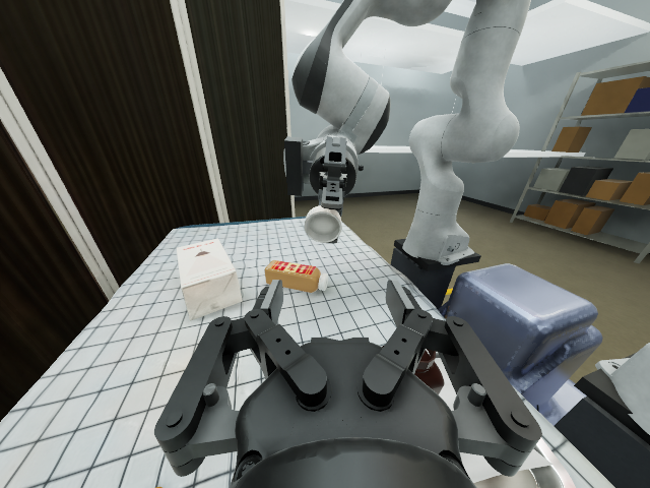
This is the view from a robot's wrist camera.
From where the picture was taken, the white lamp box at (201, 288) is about 411 mm away.
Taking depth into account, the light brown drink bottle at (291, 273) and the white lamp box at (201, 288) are 188 mm apart.
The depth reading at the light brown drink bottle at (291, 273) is 498 mm.
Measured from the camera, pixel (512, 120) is 426 mm away.
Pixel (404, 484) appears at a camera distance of 43 mm.
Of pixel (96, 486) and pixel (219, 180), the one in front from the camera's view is pixel (96, 486).
